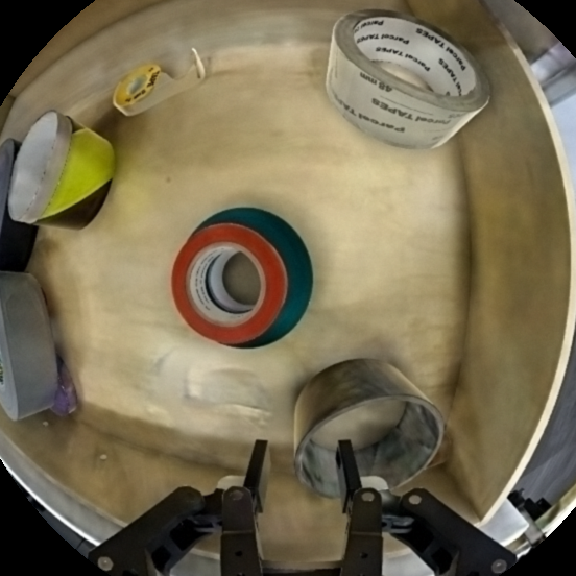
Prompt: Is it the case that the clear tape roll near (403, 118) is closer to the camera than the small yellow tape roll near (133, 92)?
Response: Yes.

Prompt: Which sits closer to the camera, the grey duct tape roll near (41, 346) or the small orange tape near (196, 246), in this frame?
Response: The small orange tape, I think.

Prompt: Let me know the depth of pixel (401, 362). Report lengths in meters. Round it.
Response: Its depth is about 0.14 m.

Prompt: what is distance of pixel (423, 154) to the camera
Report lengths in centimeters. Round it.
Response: Maybe 13 cm.

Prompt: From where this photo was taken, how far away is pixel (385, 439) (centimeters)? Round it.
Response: Roughly 14 cm.

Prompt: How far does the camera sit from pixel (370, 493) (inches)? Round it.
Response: 3 in.

